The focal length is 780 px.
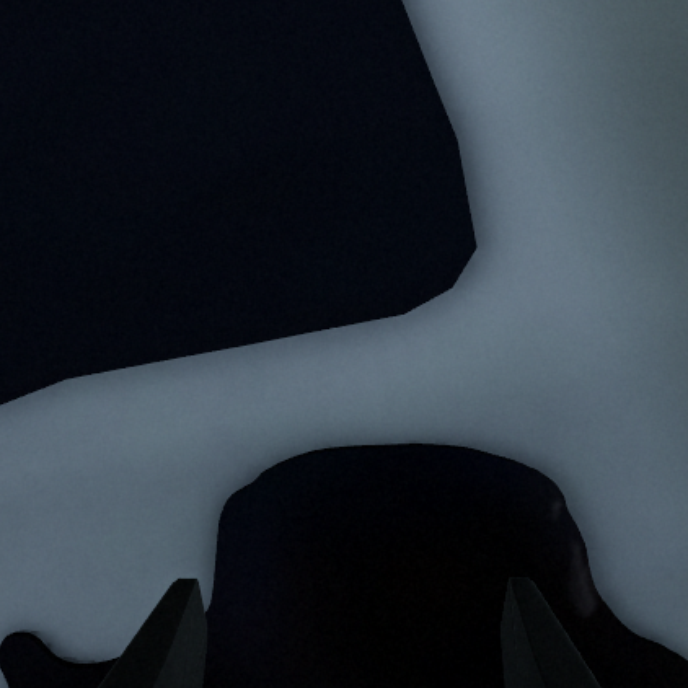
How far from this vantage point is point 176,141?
19.6 cm

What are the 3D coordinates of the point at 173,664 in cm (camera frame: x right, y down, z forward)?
(-2.2, 4.1, 10.2)

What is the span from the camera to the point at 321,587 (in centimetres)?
24.8

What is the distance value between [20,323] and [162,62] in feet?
0.278

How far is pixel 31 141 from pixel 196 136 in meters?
0.041

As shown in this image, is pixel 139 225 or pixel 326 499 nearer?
pixel 139 225

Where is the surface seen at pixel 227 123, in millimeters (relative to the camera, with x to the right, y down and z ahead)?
(-29, -55, 194)

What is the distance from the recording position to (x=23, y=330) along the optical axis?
223 millimetres

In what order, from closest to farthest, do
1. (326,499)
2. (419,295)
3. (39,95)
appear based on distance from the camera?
(39,95)
(419,295)
(326,499)

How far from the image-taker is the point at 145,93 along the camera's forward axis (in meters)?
0.192

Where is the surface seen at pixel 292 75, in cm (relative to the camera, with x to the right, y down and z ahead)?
(-1.3, -6.7, 19.4)

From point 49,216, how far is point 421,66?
4.15 inches

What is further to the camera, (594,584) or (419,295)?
(594,584)

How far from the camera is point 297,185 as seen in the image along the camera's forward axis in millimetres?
204

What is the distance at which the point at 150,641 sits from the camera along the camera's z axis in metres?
0.101

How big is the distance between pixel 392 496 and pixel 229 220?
0.099 m

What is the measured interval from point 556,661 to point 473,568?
0.517 ft

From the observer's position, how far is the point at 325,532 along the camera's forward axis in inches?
9.58

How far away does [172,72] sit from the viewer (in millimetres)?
190

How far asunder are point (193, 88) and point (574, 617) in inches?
7.73

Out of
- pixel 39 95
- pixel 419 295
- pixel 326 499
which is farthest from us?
pixel 326 499

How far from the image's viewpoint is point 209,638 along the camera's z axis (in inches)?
10.32

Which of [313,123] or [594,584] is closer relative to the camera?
[313,123]
